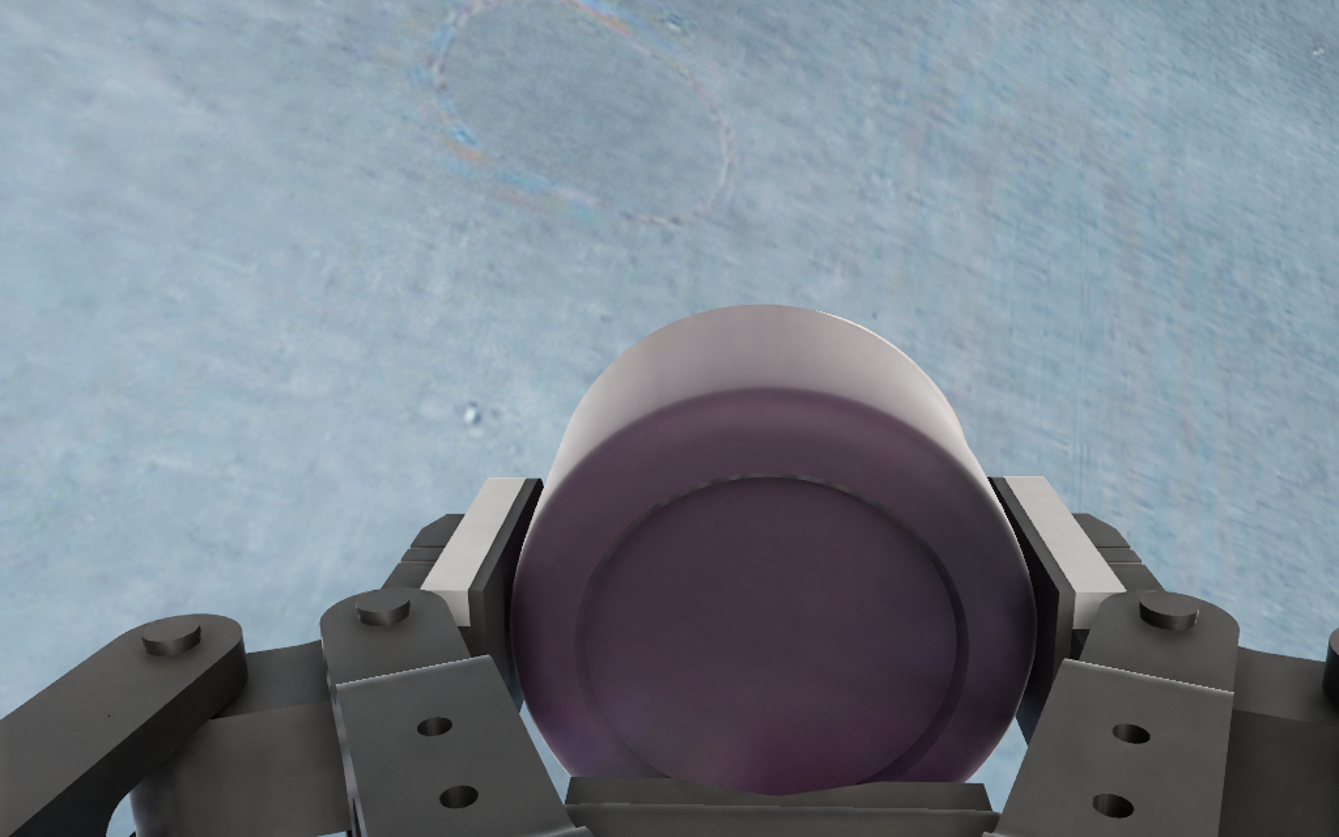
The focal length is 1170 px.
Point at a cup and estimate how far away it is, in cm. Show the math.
Position in the image: (759, 627)
Edge pixels: (529, 526), (1028, 574)
Apparent size = √((1028 - 529)² + (574 - 526)²) = 501 px
Real size ≈ 5.2 cm
Distance from the camera = focal length · real size / apparent size = 1170 · 5.2 / 501 = 12.1 cm
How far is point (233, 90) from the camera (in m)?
0.306
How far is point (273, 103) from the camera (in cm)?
30.9
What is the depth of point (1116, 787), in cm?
7.4
